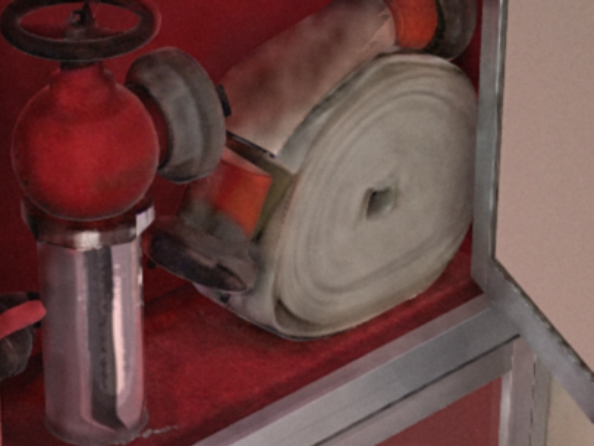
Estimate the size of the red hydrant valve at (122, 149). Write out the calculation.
Real span ~ 16.7 cm
Opposite edges: (13, 165), (225, 134)
Span in pixels = sqrt((225 - 13)**2 + (165 - 134)**2) = 214 px
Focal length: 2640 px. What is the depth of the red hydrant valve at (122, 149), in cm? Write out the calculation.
Distance = focal length * real span / span in pixels = 2640 * 16.7 / 214 = 206.0 cm
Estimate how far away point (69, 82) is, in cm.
198.2
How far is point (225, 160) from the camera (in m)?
2.137
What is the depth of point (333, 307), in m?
2.248
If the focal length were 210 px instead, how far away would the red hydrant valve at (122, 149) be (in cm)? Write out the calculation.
Distance = focal length * real span / span in pixels = 210 * 16.7 / 214 = 16.4 cm
